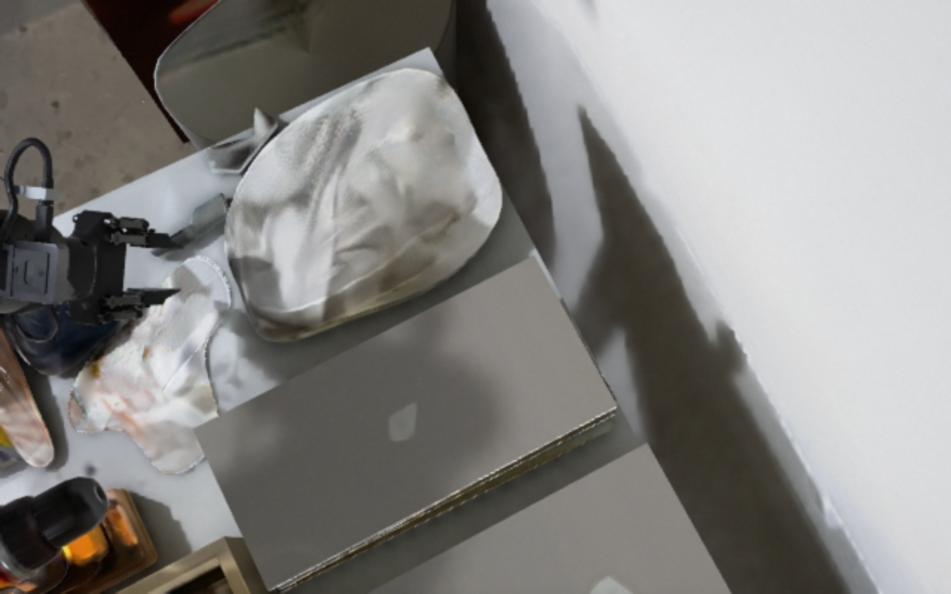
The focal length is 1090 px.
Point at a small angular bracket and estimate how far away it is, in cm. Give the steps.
Pixel: (223, 155)
Endpoints: (212, 169), (273, 118)
Span in the image = sqrt((273 - 212)**2 + (169 - 118)**2) = 80 px
True span ~ 7.6 cm
Distance from the camera = focal length * true span / span in the image = 1090 * 7.6 / 80 = 103.5 cm
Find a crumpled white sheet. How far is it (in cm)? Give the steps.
Pixel: (158, 406)
Endpoints: (130, 435), (215, 264)
Span in the image = sqrt((215 - 130)**2 + (435 - 264)**2) = 191 px
True span ~ 17.5 cm
Distance from the camera = focal length * true span / span in the image = 1090 * 17.5 / 191 = 99.9 cm
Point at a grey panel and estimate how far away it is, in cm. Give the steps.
Pixel: (384, 432)
Endpoints: (230, 510), (577, 333)
Span in the image = sqrt((577 - 230)**2 + (510 - 333)**2) = 390 px
True span ~ 32.3 cm
Distance from the camera = focal length * true span / span in the image = 1090 * 32.3 / 390 = 90.3 cm
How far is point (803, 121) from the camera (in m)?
0.72
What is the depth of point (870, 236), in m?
0.70
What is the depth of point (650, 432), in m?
1.65
